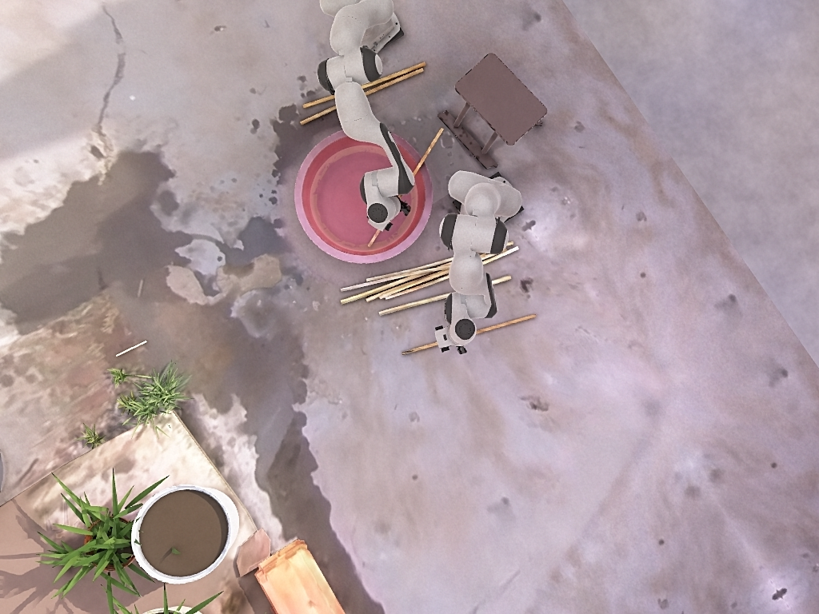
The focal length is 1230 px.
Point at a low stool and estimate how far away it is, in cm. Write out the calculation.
Pixel: (512, 113)
Endpoints: (460, 78), (518, 140)
Apparent size = sqrt((518 - 460)**2 + (140 - 78)**2) = 85 px
True size ~ 30.2 cm
Depth = focal length * true size / apparent size = 1230 * 30.2 / 85 = 437.0 cm
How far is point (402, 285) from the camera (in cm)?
450.1
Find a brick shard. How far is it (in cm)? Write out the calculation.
Pixel: (252, 551)
Endpoints: (237, 566), (269, 538)
Apparent size = sqrt((269 - 237)**2 + (566 - 538)**2) = 43 px
True size ~ 14.8 cm
Depth = focal length * true size / apparent size = 1230 * 14.8 / 43 = 423.3 cm
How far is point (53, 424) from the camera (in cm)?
445.7
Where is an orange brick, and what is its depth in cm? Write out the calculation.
Pixel: (279, 575)
Endpoints: (271, 604), (322, 575)
Apparent size = sqrt((322 - 271)**2 + (604 - 575)**2) = 59 px
True size ~ 21.8 cm
Depth = focal length * true size / apparent size = 1230 * 21.8 / 59 = 454.5 cm
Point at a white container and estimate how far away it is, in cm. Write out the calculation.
Pixel: (173, 511)
Endpoints: (154, 577), (210, 487)
Apparent size = sqrt((210 - 154)**2 + (577 - 487)**2) = 106 px
True size ~ 34.4 cm
Depth = focal length * true size / apparent size = 1230 * 34.4 / 106 = 399.2 cm
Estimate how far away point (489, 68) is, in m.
4.364
